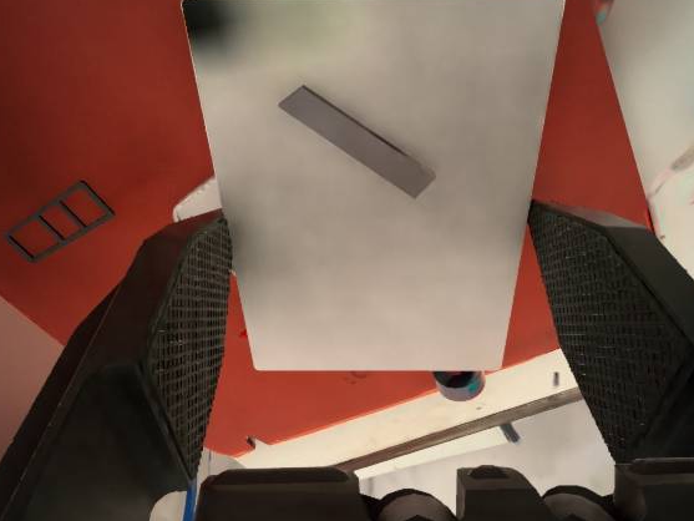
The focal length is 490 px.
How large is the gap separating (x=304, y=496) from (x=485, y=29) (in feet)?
0.245

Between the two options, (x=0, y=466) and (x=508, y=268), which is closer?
(x=0, y=466)

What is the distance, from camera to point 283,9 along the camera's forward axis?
0.076 meters

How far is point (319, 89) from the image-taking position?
83 millimetres

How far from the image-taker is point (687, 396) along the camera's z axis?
2.44 inches

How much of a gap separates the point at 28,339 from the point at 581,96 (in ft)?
5.043

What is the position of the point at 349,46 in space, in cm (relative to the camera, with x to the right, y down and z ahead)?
(0.0, -3.5, 7.9)

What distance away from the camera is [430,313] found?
0.115 metres

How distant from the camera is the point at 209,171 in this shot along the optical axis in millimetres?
141

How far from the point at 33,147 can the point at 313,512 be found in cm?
14.8

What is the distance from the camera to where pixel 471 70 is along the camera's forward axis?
8.2cm

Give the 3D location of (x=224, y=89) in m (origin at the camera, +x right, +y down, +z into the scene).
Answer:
(-0.021, -0.029, 0.083)

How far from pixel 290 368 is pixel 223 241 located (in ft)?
0.148

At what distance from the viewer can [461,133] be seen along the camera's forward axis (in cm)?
8.8

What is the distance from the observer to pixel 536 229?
10.3cm

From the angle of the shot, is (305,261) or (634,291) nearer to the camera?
(634,291)

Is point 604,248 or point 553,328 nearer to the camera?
point 604,248

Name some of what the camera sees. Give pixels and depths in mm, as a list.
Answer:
- off-white rectangular slab (338, 273): 108 mm
